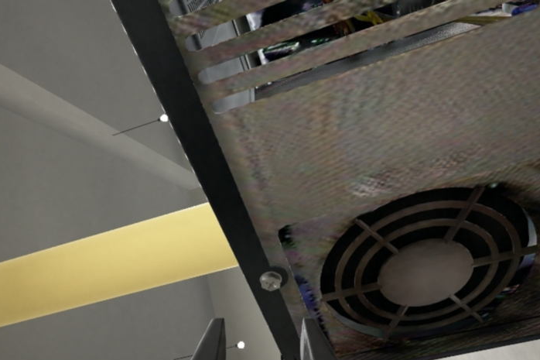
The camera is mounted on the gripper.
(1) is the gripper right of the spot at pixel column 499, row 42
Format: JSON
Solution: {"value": false}
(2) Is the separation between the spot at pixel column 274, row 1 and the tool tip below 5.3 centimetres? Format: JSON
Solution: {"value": false}
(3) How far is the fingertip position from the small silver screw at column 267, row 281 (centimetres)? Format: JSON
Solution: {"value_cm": 2.2}
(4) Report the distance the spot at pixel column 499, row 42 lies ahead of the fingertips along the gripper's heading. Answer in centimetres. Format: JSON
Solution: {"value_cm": 2.6}
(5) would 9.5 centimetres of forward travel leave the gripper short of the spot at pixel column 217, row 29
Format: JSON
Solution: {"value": true}
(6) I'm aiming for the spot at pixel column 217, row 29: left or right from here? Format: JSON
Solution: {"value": "left"}
